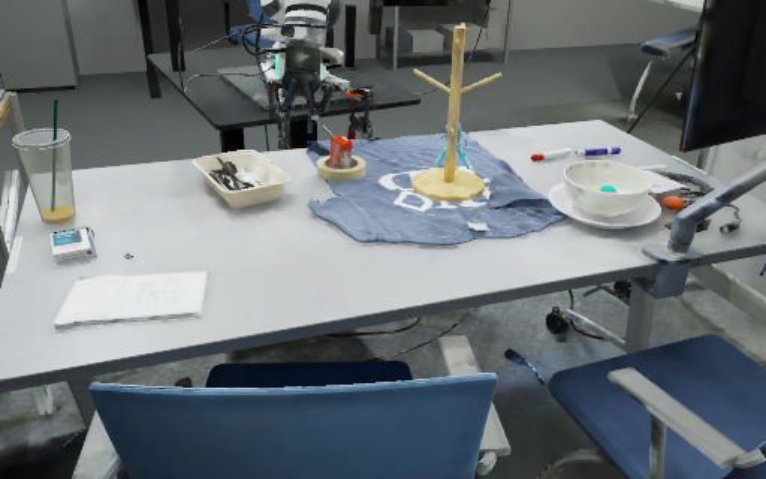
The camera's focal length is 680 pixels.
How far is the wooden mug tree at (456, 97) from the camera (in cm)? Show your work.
Real span ≈ 35.7 cm
Edges: (455, 201), (457, 27)
Apparent span = √((457 − 455)² + (201 − 27)²) = 174 px
Depth = focal length × real span ÷ apparent span = 680 × 35.7 ÷ 174 = 139.5 cm
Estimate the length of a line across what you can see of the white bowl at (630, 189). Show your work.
Real span ≈ 16.4 cm
Edges: (565, 188), (650, 188)
Apparent span = 650 − 565 = 85 px
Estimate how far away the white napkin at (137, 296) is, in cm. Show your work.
Real span ≈ 21.9 cm
Edges: (62, 303), (206, 290)
Apparent span = √((206 − 62)² + (303 − 290)²) = 145 px
Depth = focal length × real span ÷ apparent span = 680 × 21.9 ÷ 145 = 102.7 cm
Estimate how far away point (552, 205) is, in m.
1.44
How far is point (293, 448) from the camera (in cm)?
76.4
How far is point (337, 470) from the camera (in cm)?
81.0
